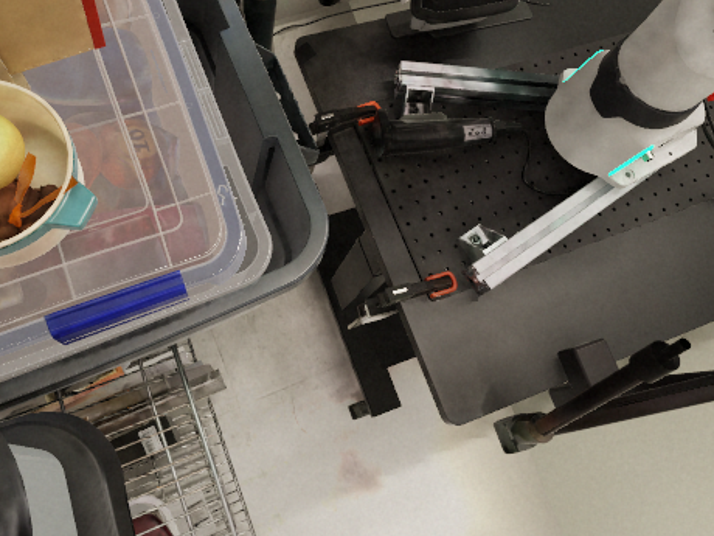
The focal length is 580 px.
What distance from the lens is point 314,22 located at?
5.677 feet

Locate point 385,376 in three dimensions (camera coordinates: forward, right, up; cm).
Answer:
(139.6, 6.5, -25.3)

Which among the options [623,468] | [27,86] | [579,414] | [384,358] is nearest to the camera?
[27,86]

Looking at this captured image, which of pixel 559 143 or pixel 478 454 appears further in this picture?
pixel 478 454

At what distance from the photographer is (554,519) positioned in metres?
1.480

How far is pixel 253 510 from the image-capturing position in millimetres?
1341

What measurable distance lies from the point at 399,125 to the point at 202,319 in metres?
0.433

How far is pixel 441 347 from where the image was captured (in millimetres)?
775

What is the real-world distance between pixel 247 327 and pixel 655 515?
3.646ft

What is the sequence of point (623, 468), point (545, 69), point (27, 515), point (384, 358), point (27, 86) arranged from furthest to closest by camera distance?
point (623, 468), point (384, 358), point (545, 69), point (27, 86), point (27, 515)

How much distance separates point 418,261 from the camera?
79.4 centimetres

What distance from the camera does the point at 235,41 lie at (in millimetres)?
574

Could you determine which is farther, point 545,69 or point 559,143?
point 545,69

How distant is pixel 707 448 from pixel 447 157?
125.5cm

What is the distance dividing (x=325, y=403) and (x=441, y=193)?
0.773 metres

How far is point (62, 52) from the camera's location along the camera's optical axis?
0.438 m

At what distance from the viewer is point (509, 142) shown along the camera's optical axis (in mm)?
876

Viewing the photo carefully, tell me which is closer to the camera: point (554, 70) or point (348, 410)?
point (554, 70)

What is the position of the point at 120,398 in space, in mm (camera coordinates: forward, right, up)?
(1188, -490, -269)

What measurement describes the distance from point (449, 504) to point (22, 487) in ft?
4.526

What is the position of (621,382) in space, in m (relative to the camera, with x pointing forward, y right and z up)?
(0.548, 0.235, -0.102)

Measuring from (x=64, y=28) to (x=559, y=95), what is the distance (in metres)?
0.640

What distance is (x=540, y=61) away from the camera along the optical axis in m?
0.929
